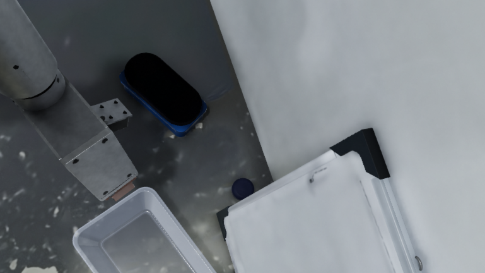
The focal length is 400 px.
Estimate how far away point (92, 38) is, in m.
0.591
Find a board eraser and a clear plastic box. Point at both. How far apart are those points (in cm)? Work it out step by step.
Board eraser: at (144, 78), depth: about 54.2 cm
Clear plastic box: at (171, 266), depth: about 54.9 cm
Offset across the image: about 26.0 cm
Depth offset = 54.9 - 54.2 = 0.7 cm
Total distance = sqrt(offset across the image^2 + depth offset^2) = sqrt(26.0^2 + 0.7^2) = 26.0 cm
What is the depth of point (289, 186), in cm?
41.1
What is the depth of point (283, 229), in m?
0.436
